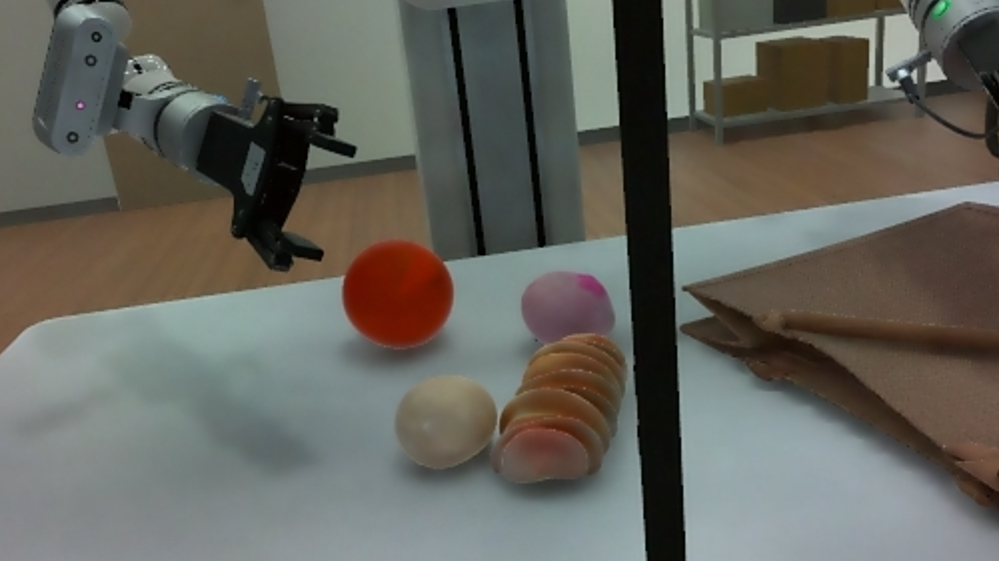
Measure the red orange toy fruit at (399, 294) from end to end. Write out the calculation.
True size ~ 8.4 cm
Endpoints: (341, 294), (453, 294)
Size in the image = 453 - 341 = 112 px
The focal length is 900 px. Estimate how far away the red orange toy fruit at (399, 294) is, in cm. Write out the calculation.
Depth = focal length * true size / size in the image = 900 * 8.4 / 112 = 67.5 cm
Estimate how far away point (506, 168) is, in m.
1.09
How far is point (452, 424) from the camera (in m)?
0.51
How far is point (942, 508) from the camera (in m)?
0.44
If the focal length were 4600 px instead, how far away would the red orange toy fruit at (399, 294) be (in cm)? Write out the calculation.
Depth = focal length * true size / size in the image = 4600 * 8.4 / 112 = 345.0 cm
